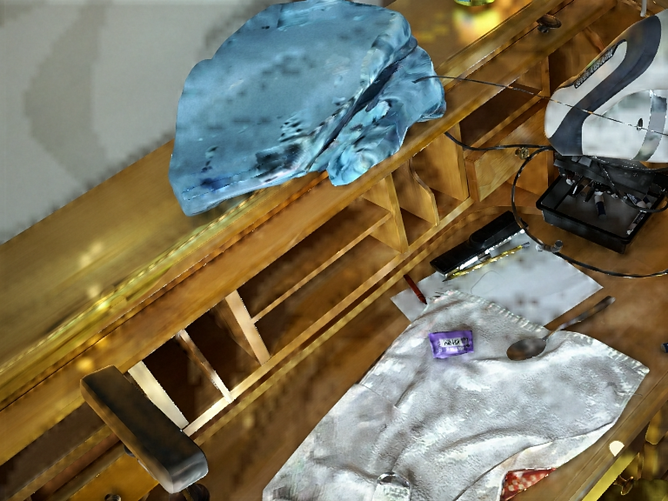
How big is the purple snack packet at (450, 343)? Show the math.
Physical span ≈ 6.7 cm
Endpoints: (431, 346), (473, 340)
Span in pixels = √((473 − 431)² + (346 − 340)²) = 42 px
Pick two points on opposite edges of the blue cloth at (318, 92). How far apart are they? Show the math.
Physical span ≈ 31.6 cm
Endpoints: (176, 122), (433, 68)
Span in pixels = √((433 − 176)² + (122 − 68)²) = 263 px
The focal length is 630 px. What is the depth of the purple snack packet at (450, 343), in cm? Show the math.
Distance from the camera = focal length × physical span ÷ span in pixels = 630 × 6.7 ÷ 42 = 100.5 cm
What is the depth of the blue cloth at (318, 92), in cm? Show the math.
Distance from the camera = focal length × physical span ÷ span in pixels = 630 × 31.6 ÷ 263 = 75.7 cm
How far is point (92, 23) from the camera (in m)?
0.804
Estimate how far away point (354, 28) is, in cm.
75.8
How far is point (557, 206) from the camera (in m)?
1.161
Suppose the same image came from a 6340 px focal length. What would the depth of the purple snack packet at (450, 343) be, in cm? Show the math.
Distance from the camera = focal length × physical span ÷ span in pixels = 6340 × 6.7 ÷ 42 = 1011.4 cm
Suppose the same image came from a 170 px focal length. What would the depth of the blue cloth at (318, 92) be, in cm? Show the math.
Distance from the camera = focal length × physical span ÷ span in pixels = 170 × 31.6 ÷ 263 = 20.4 cm
